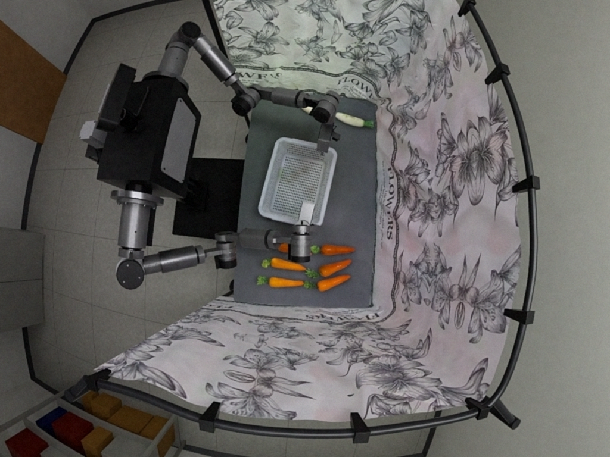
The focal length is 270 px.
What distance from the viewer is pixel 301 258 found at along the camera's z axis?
701 millimetres

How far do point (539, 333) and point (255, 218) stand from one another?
5.320 ft

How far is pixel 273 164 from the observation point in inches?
41.50

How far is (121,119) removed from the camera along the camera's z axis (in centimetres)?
48.9

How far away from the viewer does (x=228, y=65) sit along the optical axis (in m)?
0.721

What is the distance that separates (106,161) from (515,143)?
2074mm

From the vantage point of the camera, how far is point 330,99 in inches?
28.57

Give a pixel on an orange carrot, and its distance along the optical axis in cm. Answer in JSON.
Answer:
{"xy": [324, 287], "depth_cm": 108.1}

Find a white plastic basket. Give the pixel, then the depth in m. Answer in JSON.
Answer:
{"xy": [270, 213], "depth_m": 1.033}

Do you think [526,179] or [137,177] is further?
[137,177]

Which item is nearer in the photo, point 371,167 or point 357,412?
point 357,412

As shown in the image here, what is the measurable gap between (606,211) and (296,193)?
1476 mm

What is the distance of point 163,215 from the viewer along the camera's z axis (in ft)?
6.077

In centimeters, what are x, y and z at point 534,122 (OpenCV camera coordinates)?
(138.9, -64.3, 111.6)

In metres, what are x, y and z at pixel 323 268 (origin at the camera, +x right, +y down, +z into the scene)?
(0.076, 0.164, 1.086)

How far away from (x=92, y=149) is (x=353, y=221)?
1.052 m

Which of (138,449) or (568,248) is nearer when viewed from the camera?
(568,248)

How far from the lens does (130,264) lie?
22.06 inches

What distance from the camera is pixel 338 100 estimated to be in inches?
29.52
